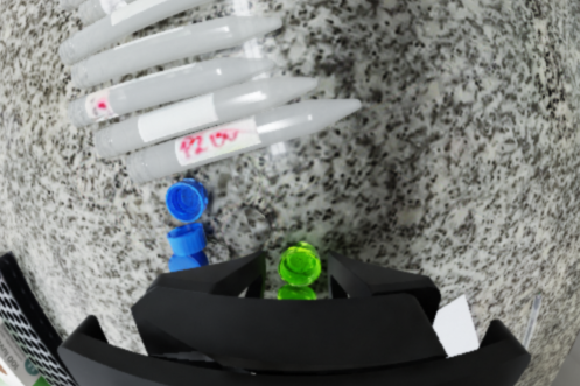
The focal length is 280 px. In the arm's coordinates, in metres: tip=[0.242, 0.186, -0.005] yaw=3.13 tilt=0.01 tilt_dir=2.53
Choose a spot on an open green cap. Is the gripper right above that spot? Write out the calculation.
Open green cap: at (297, 257)
Spot straight below the gripper: (296, 256)
Error right in the picture ~ 0.000 m
Error up in the picture ~ -0.001 m
Picture right, in the arm's axes = (cos(yaw), sin(yaw)) = (cos(3.13), sin(3.13)) = (-1.000, 0.012)
Picture up, in the arm's axes = (-sin(yaw), cos(yaw)) = (-0.012, -1.000)
Move = error right * picture right + error up * picture up = 0.000 * (-1.000, 0.012) + (-0.001) * (-0.012, -1.000) = (0.000, 0.001) m
Target = tip + move = (0.242, 0.186) + (0.000, 0.001) = (0.242, 0.187) m
Length of the move = sqrt(0.000**2 + 0.001**2) = 0.001 m
Lined up (within 0.02 m)? 0.001 < 0.02, so yes
